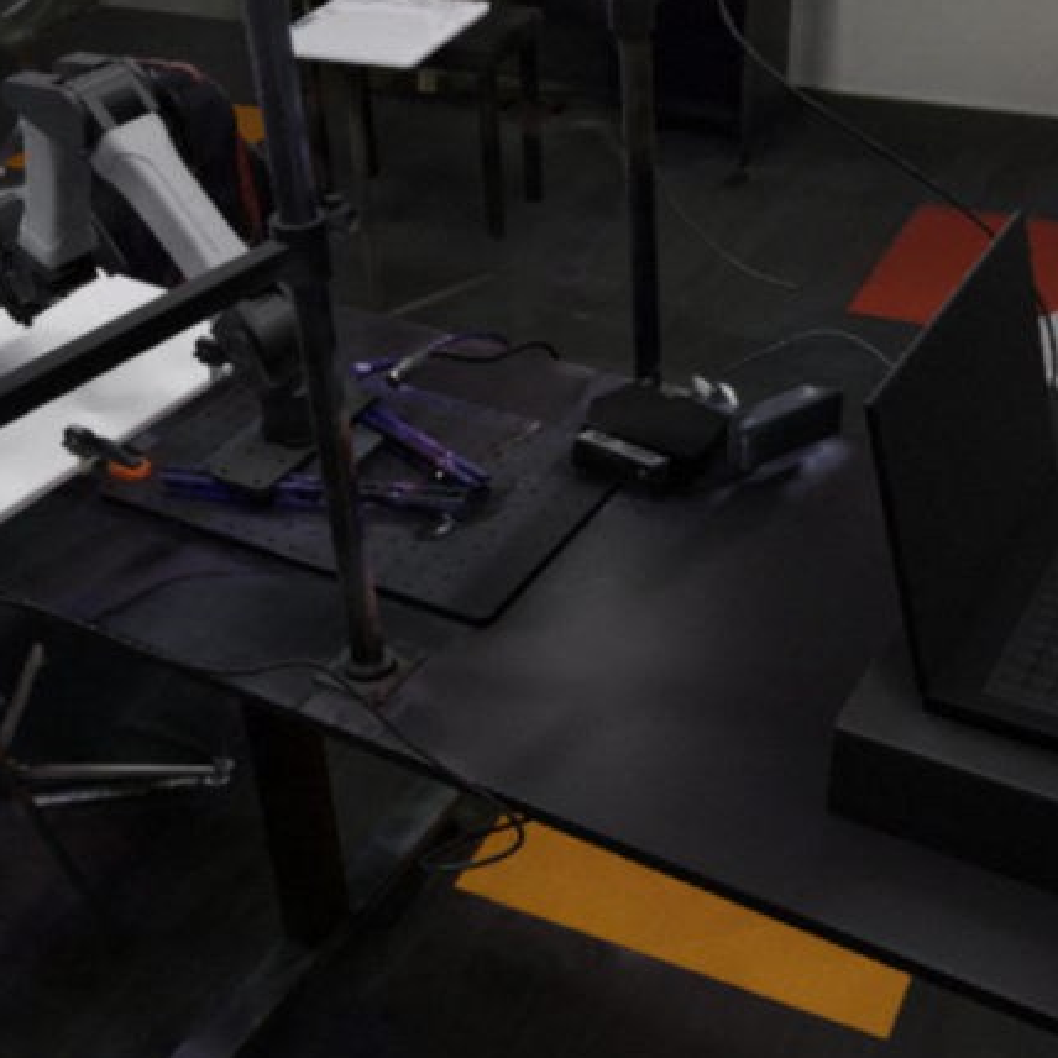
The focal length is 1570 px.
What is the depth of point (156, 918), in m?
2.179
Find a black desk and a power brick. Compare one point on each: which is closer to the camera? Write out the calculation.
Black desk: pixel (621, 631), depth: about 134.6 cm
Power brick: pixel (676, 443), depth: about 150.1 cm
Compare the depths: 134.6 < 150.1
Closer: black desk
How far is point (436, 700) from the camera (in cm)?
128.7
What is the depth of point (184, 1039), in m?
2.014
